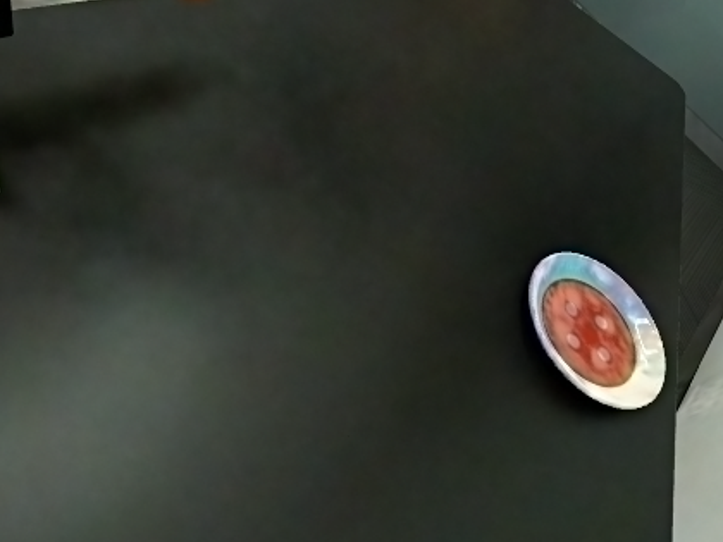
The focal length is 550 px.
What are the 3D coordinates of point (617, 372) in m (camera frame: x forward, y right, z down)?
(0.280, 0.133, 0.053)

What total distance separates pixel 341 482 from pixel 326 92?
8.17 inches

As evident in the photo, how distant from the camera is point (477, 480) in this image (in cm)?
22.3

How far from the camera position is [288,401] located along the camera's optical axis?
0.209 metres

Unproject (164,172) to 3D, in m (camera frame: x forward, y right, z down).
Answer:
(0.238, -0.084, -0.042)

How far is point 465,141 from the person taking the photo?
337 mm

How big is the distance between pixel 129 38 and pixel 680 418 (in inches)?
57.78

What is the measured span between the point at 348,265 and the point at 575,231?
0.540ft

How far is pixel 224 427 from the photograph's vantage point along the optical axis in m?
0.195

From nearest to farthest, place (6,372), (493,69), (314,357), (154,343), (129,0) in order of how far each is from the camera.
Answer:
(6,372) → (154,343) → (314,357) → (129,0) → (493,69)

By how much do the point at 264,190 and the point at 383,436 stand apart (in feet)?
0.399

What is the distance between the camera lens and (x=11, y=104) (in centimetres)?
22.5

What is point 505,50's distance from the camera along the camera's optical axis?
418mm

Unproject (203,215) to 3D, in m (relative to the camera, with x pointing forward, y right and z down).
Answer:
(0.235, -0.066, -0.023)

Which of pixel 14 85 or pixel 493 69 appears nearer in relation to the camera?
pixel 14 85

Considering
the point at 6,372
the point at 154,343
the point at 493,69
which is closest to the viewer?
the point at 6,372

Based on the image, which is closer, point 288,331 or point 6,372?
point 6,372

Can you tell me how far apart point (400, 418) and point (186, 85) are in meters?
0.186

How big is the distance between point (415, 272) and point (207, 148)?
0.372 ft

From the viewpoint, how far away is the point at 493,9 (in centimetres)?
44.6

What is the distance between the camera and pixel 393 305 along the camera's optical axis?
25.1 cm

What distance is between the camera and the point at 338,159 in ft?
0.934
